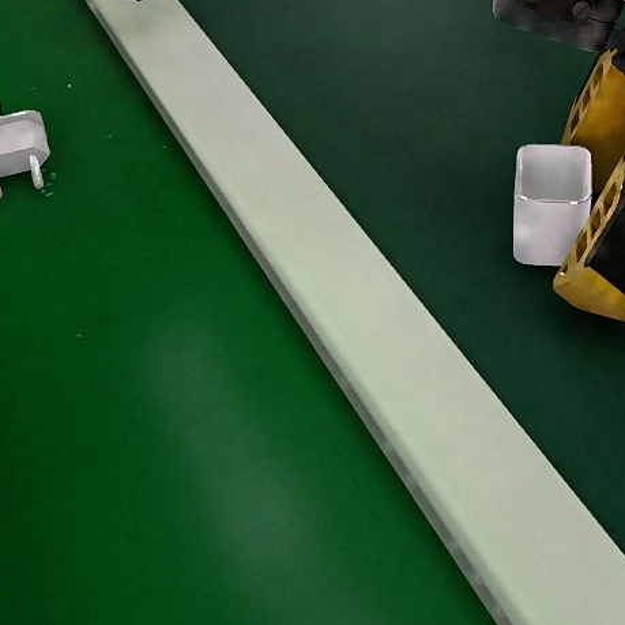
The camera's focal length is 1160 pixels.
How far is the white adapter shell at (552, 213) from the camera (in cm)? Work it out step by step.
Real span ≈ 4.9 cm
Edge pixels: (552, 144), (552, 265)
Apparent span = 265 − 144 = 121 px
Depth = focal length × real span / apparent span = 1160 × 4.9 / 121 = 47.0 cm
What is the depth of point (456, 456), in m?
0.376
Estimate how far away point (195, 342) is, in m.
0.435
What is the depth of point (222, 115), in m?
0.543
